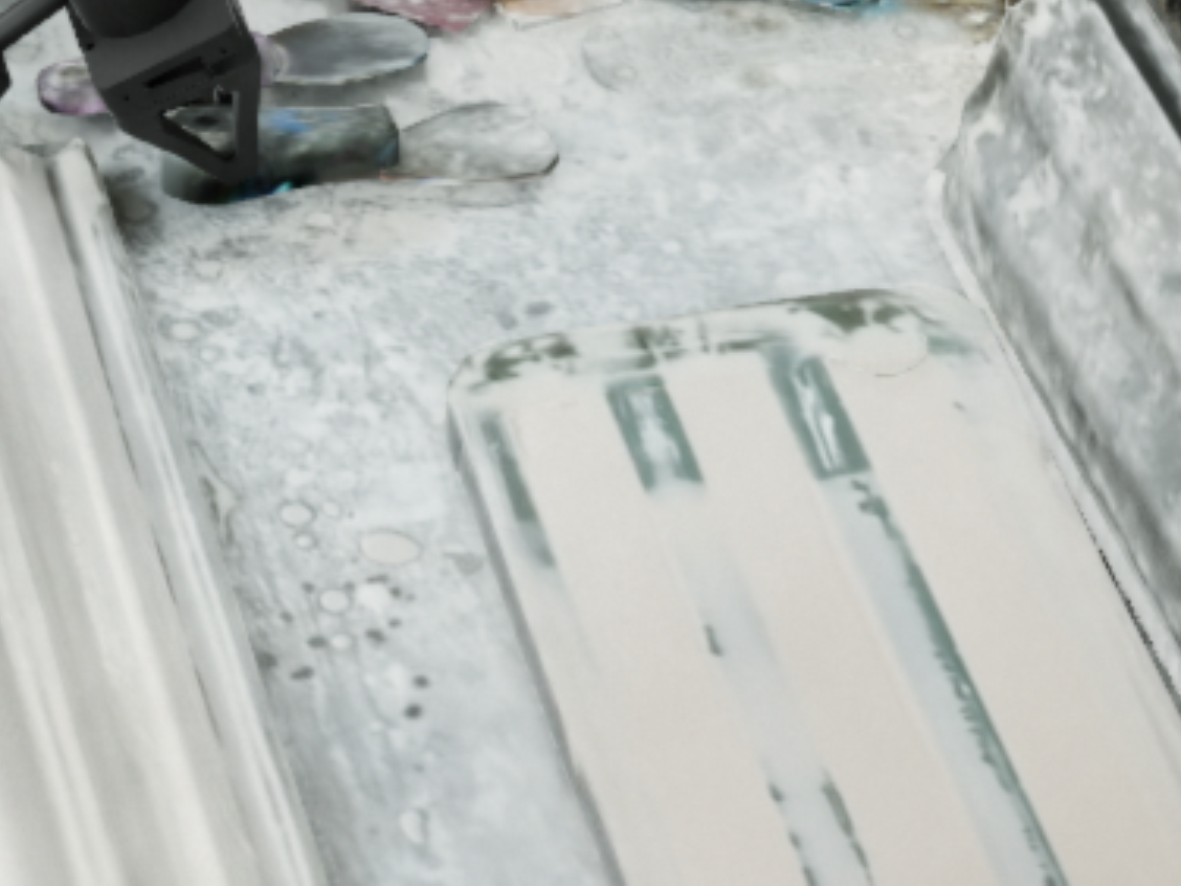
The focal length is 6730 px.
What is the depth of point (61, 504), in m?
2.702
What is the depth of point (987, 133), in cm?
284.8
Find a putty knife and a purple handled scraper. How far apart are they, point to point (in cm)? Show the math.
Putty knife: pixel (299, 146), depth ≈ 289.1 cm
Purple handled scraper: pixel (337, 45), depth ≈ 297.1 cm
Gap in the image plane ≈ 4.9 cm
Depth gap = 297.1 - 289.1 = 8.0 cm
Total distance = √(gap in the image plane² + depth gap²) = √(4.9² + 8.0²) = 9.4 cm
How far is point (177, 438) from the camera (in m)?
2.738
